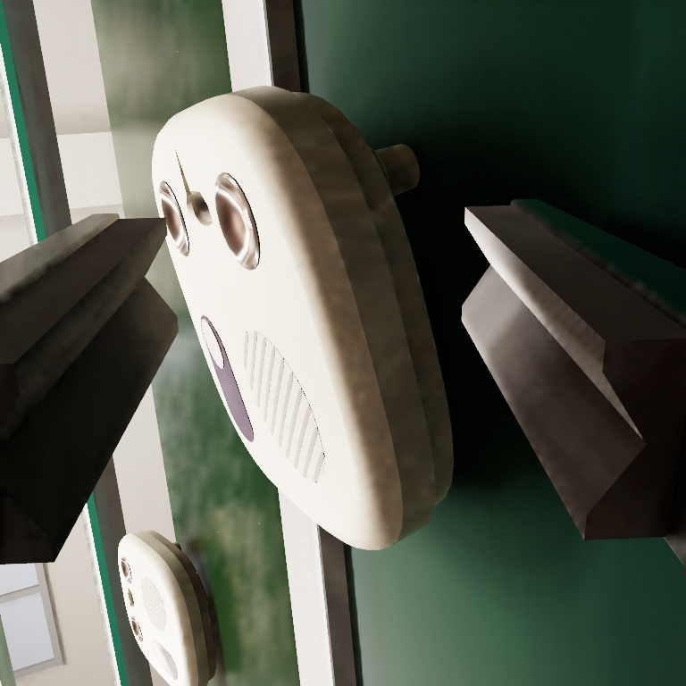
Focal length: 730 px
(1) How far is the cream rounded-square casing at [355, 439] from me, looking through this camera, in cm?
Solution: I'd say 13.8 cm.
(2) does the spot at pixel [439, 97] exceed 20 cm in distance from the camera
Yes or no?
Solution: No
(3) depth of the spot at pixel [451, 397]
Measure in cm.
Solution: About 16.7 cm from the camera.
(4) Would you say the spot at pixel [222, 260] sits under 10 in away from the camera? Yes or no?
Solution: Yes
